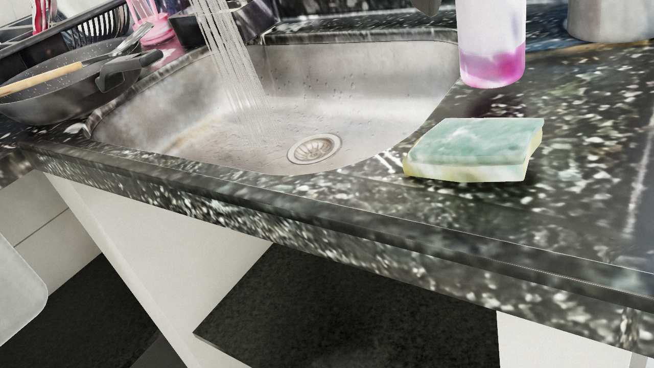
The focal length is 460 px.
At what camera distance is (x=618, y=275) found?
10.57 inches

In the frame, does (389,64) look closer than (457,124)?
No

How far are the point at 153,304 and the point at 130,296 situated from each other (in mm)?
300

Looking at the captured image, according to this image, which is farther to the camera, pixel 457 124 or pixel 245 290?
pixel 245 290

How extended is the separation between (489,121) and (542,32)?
0.272 m

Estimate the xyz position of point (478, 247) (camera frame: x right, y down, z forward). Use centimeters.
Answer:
(10.2, 4.3, 31.2)

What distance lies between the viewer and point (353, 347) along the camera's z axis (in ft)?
3.247

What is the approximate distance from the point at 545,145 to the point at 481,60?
10.6 centimetres

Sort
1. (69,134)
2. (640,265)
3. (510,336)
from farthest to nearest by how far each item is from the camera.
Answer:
(69,134) → (510,336) → (640,265)

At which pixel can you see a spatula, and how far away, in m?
(144, 30), 0.867 m

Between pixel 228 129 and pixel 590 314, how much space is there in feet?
2.661

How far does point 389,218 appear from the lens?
1.179 feet

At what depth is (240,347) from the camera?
1065 millimetres

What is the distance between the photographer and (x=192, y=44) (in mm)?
969

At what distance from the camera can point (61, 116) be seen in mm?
766

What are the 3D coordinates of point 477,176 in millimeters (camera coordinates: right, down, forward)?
(117, -6, 360)

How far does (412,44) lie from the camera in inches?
29.15

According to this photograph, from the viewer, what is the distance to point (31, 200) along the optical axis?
1.325 metres
